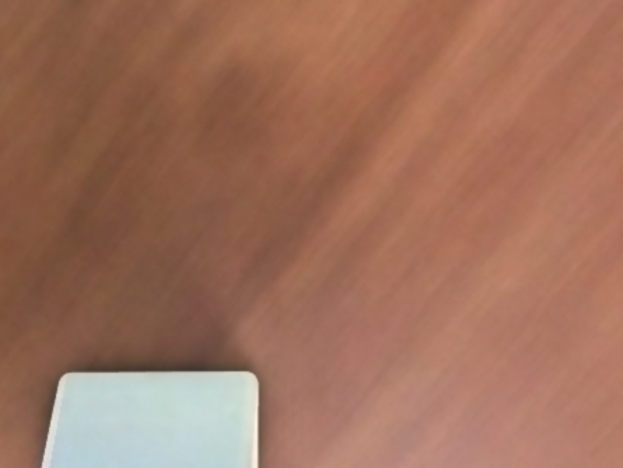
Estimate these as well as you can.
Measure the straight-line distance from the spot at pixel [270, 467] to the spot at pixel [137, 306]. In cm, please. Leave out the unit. 4.0
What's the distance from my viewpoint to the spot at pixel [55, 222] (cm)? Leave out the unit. 18.1
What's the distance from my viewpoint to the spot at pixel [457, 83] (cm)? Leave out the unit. 18.4
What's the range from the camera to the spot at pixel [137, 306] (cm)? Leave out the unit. 18.5
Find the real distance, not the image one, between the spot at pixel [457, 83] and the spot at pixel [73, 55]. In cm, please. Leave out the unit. 6.8
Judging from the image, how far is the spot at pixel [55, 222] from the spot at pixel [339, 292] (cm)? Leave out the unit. 5.3
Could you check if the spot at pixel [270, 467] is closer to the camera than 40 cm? Yep.
